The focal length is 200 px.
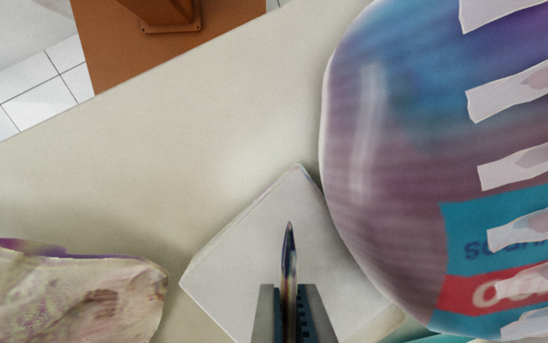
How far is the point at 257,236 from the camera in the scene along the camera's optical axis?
11.2 cm

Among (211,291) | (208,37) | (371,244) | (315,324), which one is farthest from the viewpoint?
(208,37)

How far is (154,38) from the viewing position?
59.7 centimetres

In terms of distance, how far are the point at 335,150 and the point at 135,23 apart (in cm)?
78.5

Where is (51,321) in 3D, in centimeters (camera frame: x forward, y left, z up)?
(10.0, 11.2, -7.5)

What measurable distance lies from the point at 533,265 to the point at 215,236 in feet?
0.449

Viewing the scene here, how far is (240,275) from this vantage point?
11.2cm

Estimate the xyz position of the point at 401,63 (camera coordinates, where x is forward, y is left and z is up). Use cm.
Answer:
(6.1, -3.9, 3.3)

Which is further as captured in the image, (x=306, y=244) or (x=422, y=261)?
(x=306, y=244)

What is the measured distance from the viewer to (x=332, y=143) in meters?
0.087

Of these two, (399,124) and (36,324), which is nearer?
(399,124)

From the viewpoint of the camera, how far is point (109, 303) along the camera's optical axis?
0.113 m

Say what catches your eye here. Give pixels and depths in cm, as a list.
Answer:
- pen (288, 325): 7.6 cm
- pale flat strip (536, 221): 6.1 cm
- whitish strip (491, 174): 5.8 cm

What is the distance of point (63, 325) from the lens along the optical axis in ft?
0.344

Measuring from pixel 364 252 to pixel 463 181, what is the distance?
48 mm

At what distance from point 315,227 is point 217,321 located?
0.077m

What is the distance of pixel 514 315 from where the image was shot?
0.076 m

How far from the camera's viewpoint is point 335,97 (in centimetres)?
8.3
